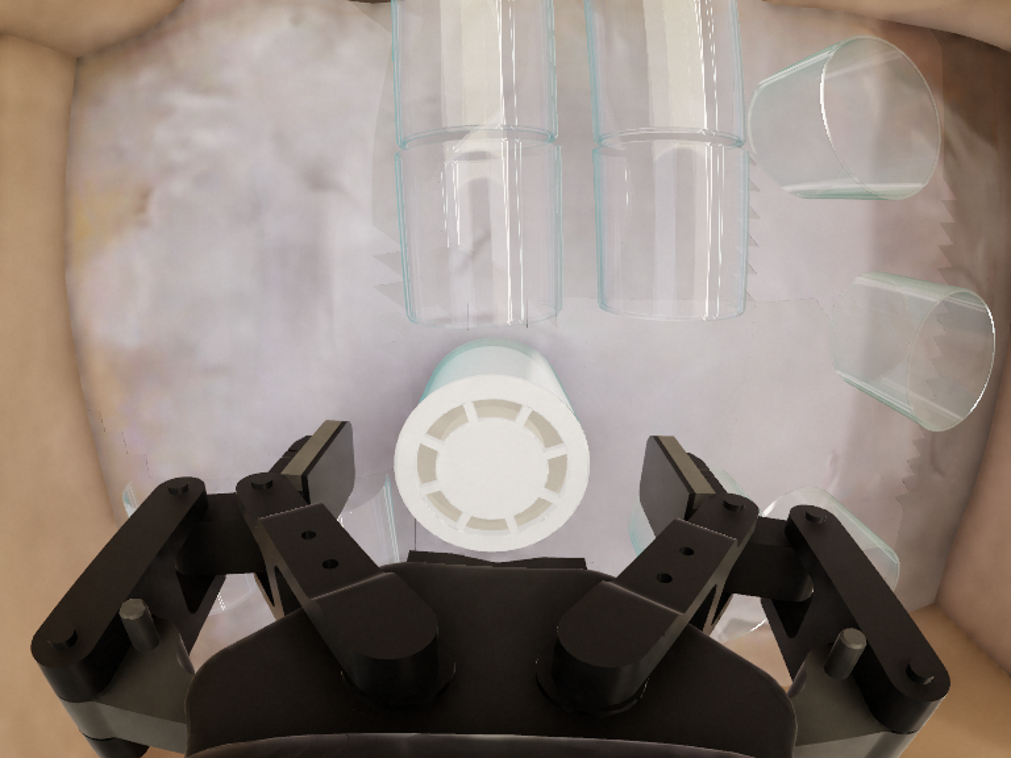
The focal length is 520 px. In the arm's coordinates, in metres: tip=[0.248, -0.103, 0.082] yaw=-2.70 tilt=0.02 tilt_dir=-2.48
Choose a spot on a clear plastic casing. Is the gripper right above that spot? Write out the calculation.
Clear plastic casing: at (778, 116)
Spot straight below the gripper: (498, 443)
Error right in the image ≈ 0.091 m
Error up in the image ≈ 0.113 m
Image right, in the arm's axes = (cos(yaw), sin(yaw)) = (cos(-2.70), sin(-2.70)) = (-0.904, -0.427)
Image up, in the arm's axes = (-sin(yaw), cos(yaw)) = (0.427, -0.904)
Move = error right * image right + error up * image up = 0.091 * (-0.904, -0.427) + 0.113 * (0.427, -0.904) = (-0.034, -0.141) m
New position = tip + move = (0.248, -0.103) + (-0.034, -0.141) = (0.214, -0.244) m
Distance to move = sqrt((-0.034)^2 + (-0.141)^2) = 0.145 m
Lined up (within 0.02 m)? 0.145 >= 0.02, so no
